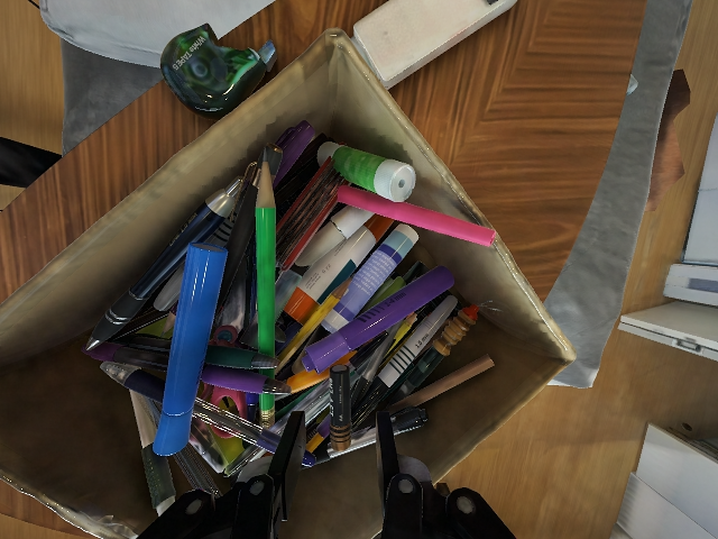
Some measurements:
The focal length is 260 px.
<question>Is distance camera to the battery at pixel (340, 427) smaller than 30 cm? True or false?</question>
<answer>True</answer>
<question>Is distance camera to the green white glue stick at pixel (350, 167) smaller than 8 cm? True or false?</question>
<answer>False</answer>
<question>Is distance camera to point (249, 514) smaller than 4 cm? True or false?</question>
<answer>False</answer>
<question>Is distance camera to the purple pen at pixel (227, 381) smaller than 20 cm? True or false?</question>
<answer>True</answer>
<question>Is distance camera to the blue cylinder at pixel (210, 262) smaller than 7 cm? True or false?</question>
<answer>False</answer>
